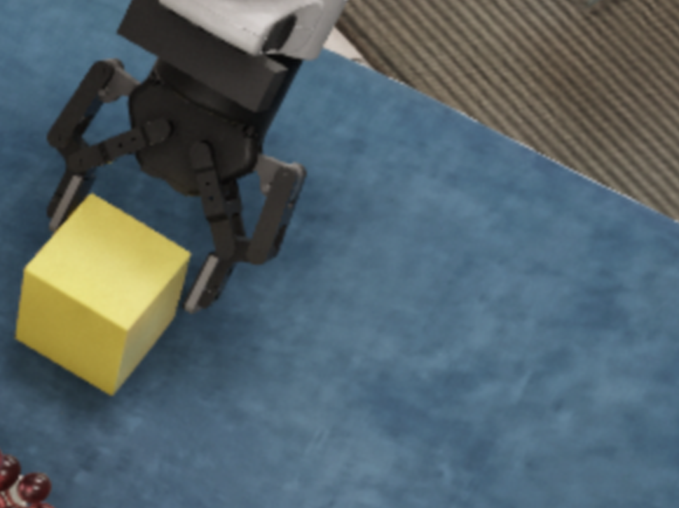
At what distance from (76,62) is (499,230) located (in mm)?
286

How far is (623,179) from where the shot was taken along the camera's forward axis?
2.190 meters

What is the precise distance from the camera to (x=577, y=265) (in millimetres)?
1792

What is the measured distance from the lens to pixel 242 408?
1.691 metres

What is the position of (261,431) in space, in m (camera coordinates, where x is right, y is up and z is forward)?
(-0.046, -0.103, 1.683)

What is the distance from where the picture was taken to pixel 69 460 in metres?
1.651

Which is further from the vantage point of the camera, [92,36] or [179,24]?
[92,36]

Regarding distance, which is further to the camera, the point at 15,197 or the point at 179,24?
the point at 15,197

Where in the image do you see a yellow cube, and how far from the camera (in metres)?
(106,272), 1.644 metres

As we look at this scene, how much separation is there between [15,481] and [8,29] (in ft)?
1.229

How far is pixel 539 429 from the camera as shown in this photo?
67.58 inches

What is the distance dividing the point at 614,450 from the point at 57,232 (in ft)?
1.160

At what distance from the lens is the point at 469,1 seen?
7.445 feet

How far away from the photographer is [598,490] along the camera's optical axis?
1698mm

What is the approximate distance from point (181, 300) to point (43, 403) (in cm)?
11.3

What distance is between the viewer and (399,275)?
1.766m

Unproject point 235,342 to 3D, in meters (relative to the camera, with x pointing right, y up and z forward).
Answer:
(-0.062, -0.053, 1.717)
